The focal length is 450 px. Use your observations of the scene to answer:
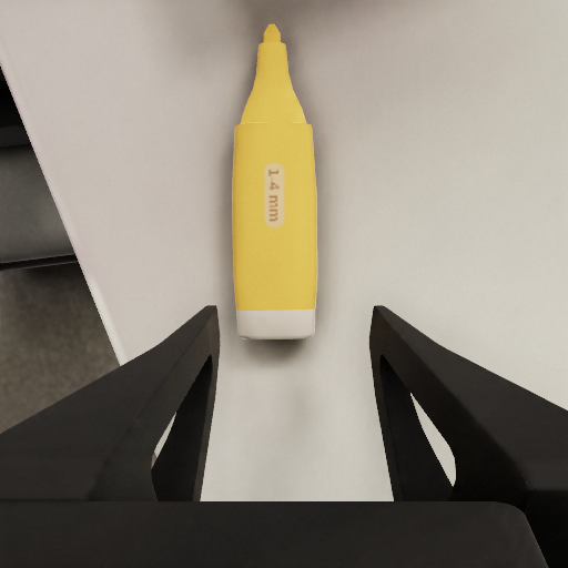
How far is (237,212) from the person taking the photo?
5.66 inches

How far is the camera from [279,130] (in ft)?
0.467

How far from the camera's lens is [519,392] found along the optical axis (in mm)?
75

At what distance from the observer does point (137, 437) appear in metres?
0.067

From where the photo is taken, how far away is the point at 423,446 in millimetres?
109

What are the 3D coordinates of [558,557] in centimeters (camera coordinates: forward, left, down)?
(6.2, -3.8, 3.8)

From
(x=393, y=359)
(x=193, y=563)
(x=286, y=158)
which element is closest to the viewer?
(x=193, y=563)

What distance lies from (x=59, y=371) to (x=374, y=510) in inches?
36.42

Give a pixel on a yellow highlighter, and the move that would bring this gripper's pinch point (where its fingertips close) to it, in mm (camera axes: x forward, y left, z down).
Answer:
[262,303], offset (11, 10, -5)

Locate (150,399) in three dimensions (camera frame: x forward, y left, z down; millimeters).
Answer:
(72, 21, 19)

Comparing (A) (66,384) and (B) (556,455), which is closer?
(B) (556,455)

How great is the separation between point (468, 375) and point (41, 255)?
71.9 cm

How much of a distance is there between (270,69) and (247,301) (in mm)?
74

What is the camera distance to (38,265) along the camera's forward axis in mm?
756

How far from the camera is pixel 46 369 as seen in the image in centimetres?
85.5

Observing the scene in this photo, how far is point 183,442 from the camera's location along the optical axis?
10.9 cm

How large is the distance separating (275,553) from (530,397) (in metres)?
0.048

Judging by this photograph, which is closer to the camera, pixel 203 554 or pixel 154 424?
pixel 203 554
